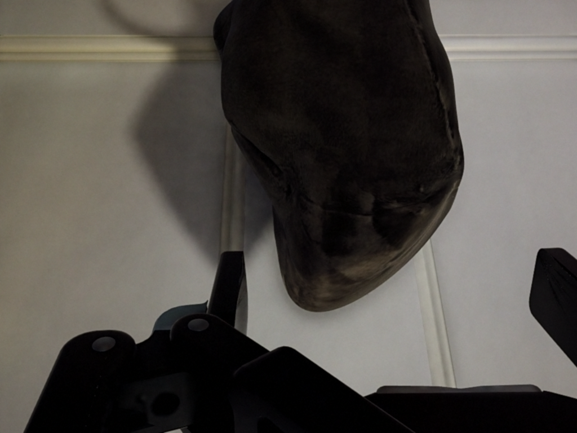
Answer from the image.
Between pixel (142, 222) and the brown hat seen at (300, 100), which is at greater depth?

pixel (142, 222)

Give an estimate of the distance between the brown hat seen at (300, 100) and pixel (65, 108). In centimetres, please. A rough figure will do. Number only.

22

What depth would a depth sensor at the camera report for pixel (529, 174)? In centimetres, please. A rough figure will do. Number only.

33

pixel (79, 260) or pixel (388, 3) nearer to camera

pixel (388, 3)

Camera-to-pixel (65, 108) range? In centimetres, please. A rough figure will do. Number only.

36

